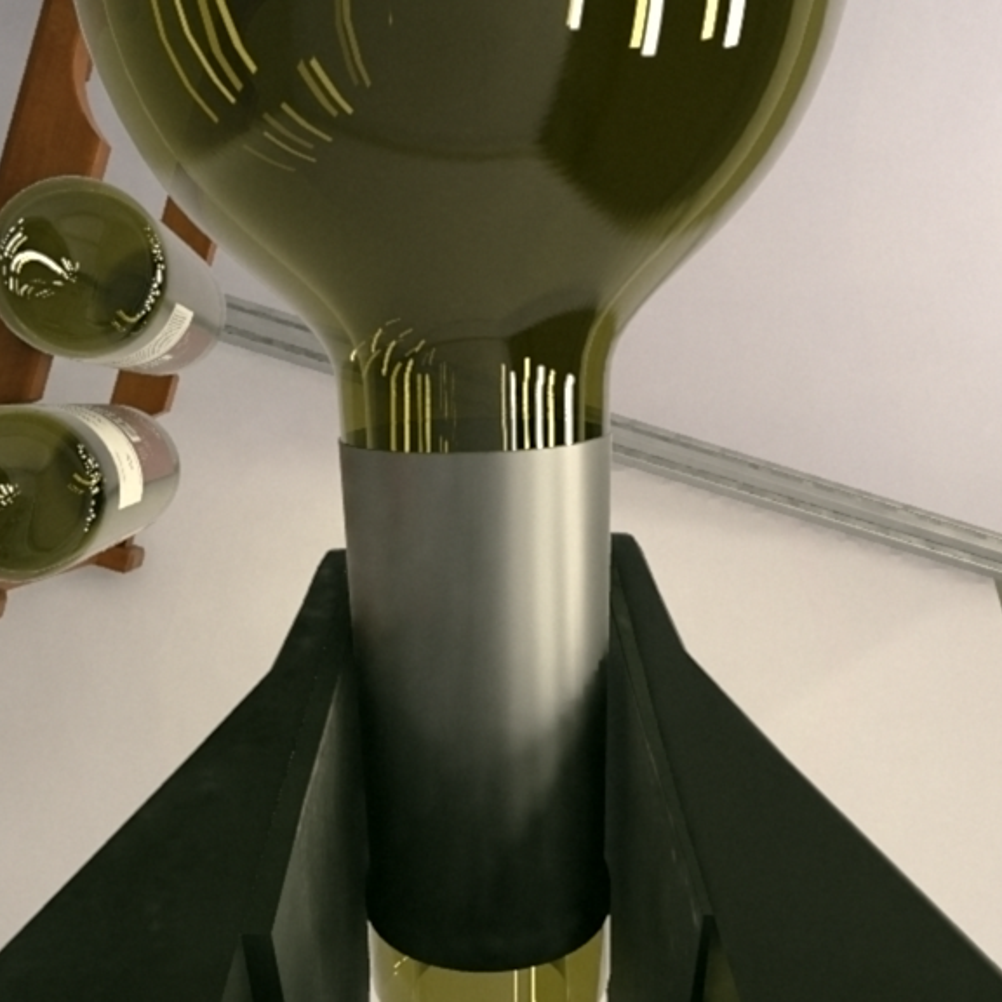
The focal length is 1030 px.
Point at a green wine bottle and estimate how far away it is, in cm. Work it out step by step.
Location: (56, 465)
Opposite edges: (51, 403), (51, 575)
Apparent size = 575 - 403 = 172 px
Physical size ≈ 7.5 cm
Depth = focal length × physical size / apparent size = 1030 × 7.5 / 172 = 44.9 cm
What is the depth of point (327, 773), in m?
0.10
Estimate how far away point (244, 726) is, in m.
0.10
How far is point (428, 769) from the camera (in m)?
0.11
